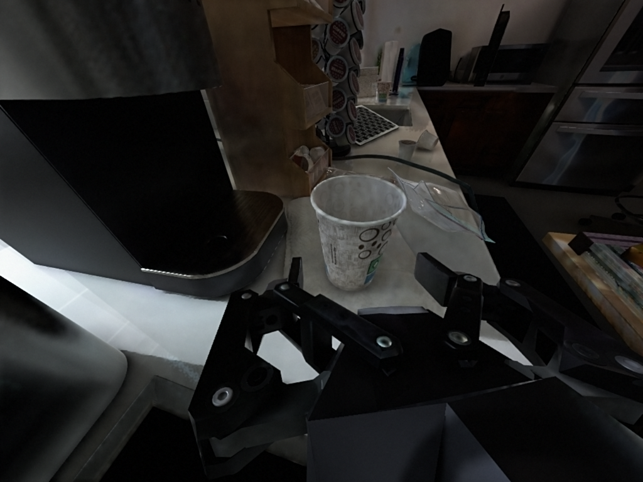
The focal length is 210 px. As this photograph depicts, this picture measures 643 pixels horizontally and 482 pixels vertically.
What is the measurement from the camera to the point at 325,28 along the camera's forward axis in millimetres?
452

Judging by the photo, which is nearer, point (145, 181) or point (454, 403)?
point (454, 403)

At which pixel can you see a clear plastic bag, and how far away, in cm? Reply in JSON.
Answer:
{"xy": [439, 214], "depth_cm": 26.6}

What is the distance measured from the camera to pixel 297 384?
2.69 inches

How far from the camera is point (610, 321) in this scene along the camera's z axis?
360 millimetres

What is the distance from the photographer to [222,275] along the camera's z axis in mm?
234

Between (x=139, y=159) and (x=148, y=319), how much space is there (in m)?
0.176

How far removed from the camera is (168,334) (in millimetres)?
220

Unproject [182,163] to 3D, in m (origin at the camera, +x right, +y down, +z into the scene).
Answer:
(-0.184, -0.102, 0.274)

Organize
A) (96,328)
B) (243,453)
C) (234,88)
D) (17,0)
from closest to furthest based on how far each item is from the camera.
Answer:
(243,453)
(17,0)
(96,328)
(234,88)

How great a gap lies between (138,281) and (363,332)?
313 millimetres

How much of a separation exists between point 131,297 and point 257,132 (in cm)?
31.0

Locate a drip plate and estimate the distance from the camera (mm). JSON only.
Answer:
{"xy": [230, 237], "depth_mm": 279}

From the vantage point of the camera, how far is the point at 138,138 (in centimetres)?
21.8

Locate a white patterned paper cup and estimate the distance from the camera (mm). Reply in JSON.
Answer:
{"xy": [368, 214], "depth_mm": 246}

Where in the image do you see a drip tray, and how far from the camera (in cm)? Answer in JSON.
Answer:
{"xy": [182, 285], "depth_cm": 24.1}

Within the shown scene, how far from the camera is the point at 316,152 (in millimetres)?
492

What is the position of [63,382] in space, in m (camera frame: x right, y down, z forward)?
(-0.178, 0.097, 0.142)

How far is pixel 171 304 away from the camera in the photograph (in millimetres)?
247

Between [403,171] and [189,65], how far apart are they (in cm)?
49.2

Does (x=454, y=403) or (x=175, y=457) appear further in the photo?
(x=175, y=457)
